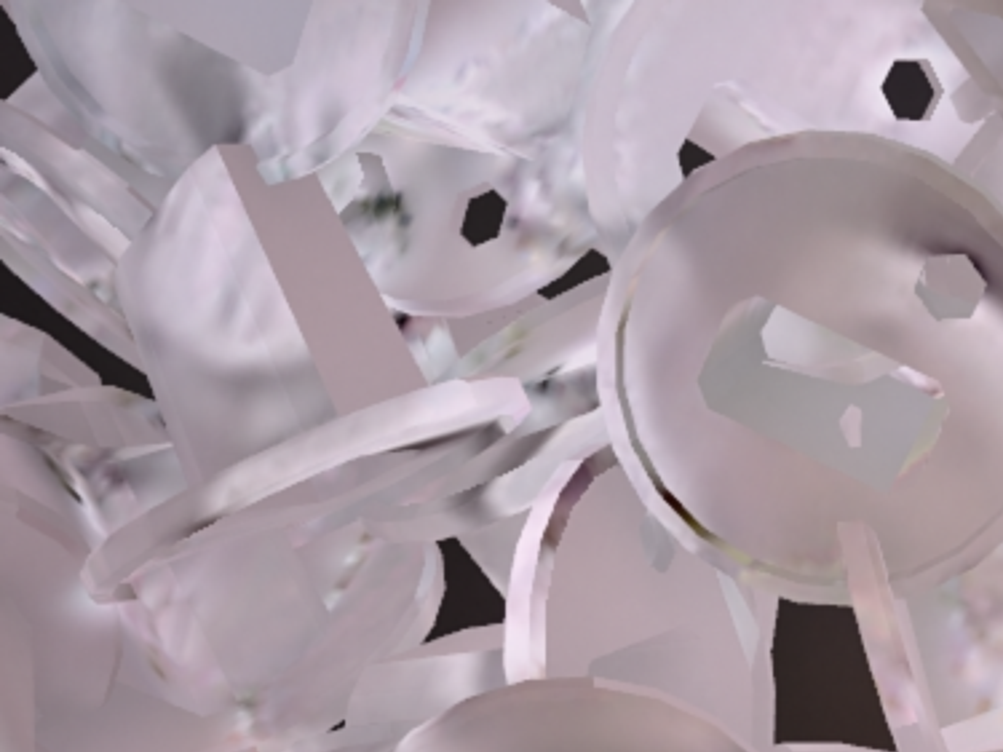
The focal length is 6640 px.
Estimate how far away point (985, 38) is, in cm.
46.2
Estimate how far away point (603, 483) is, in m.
0.466
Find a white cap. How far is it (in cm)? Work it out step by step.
Pixel: (704, 309)
Edges: (671, 533), (1001, 203)
Size in the image = sqrt((1001 - 671)^2 + (533 - 203)^2) = 467 px
Physical size ≈ 3.4 cm
Distance = focal length * physical size / size in the image = 6640 * 3.4 / 467 = 48.3 cm
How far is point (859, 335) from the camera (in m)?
0.460
